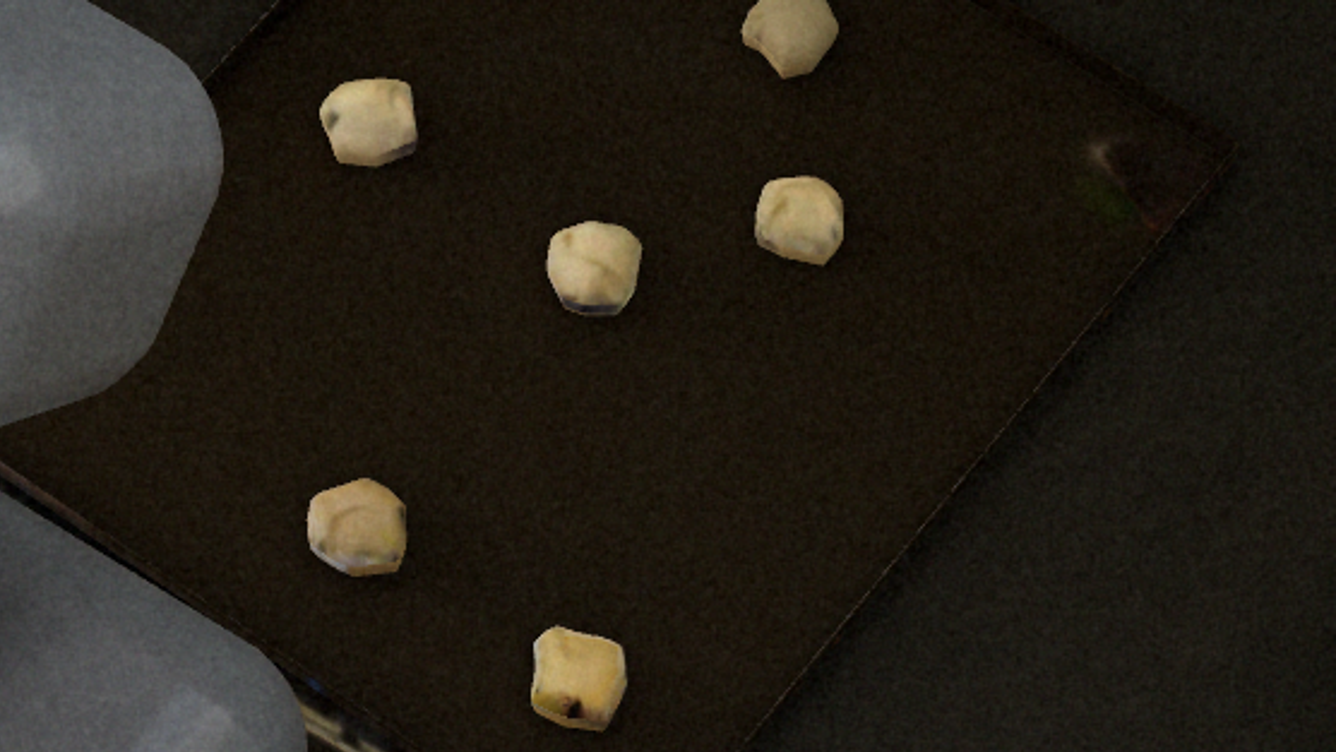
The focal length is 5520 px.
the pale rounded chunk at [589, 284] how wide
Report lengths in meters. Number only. 0.04
